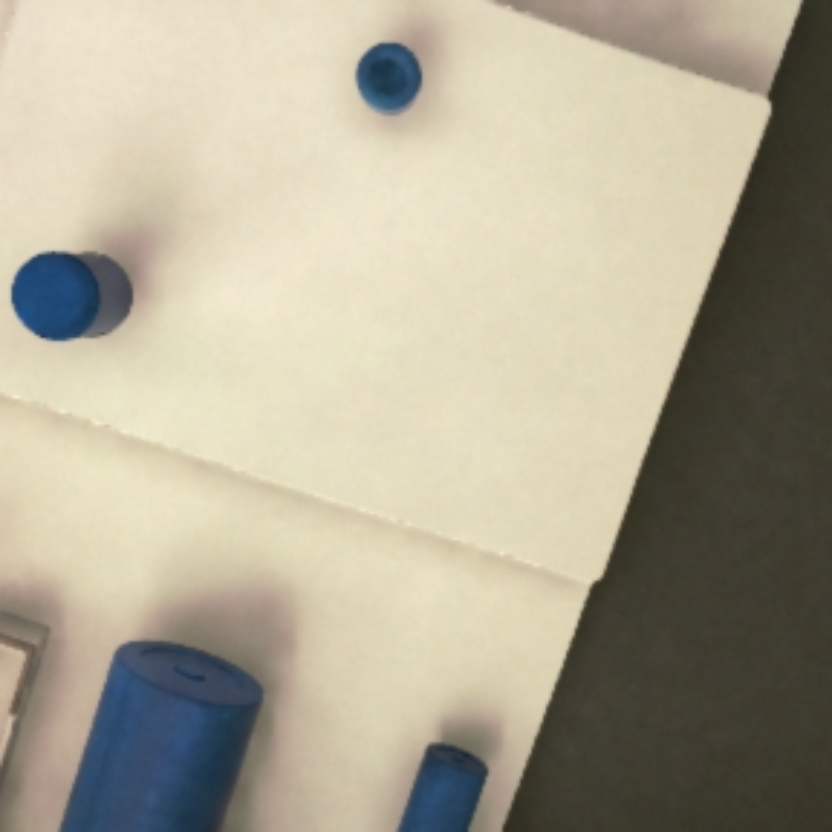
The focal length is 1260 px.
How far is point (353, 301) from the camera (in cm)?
25.8
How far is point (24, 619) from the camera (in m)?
0.28
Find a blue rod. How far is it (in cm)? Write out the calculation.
Position in the image: (65, 284)
Opposite edges: (72, 254), (72, 340)
Span in pixels = 340 - 254 = 86 px
Real span ≈ 1.5 cm
Distance = focal length × real span / span in pixels = 1260 × 1.5 / 86 = 22.0 cm
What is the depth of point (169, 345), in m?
0.26
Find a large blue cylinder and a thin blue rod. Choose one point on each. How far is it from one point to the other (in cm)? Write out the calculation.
Large blue cylinder: at (186, 781), depth ≈ 25.0 cm
Thin blue rod: at (443, 807), depth ≈ 26.9 cm
Gap across the image ≈ 5.3 cm
Depth gap = 26.9 - 25.0 = 1.9 cm
Total distance = √(gap across the image² + depth gap²) = √(5.3² + 1.9²) = 5.6 cm
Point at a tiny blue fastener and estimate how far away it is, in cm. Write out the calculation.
Position in the image: (397, 91)
Opposite edges: (388, 44), (388, 114)
Span in pixels = 114 - 44 = 70 px
Real span ≈ 1.3 cm
Distance = focal length × real span / span in pixels = 1260 × 1.3 / 70 = 23.4 cm
